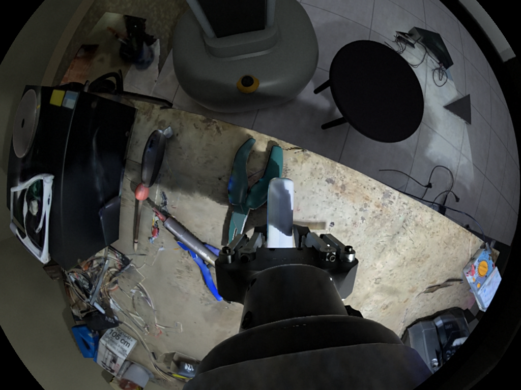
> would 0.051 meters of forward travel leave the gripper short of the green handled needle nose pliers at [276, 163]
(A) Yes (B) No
(B) No
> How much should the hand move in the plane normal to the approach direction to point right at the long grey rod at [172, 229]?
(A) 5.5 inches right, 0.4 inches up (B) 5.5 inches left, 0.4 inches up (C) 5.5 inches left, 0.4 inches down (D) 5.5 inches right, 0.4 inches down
(C) 5.5 inches left, 0.4 inches down
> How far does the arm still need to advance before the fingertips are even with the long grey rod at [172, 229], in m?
0.005 meters
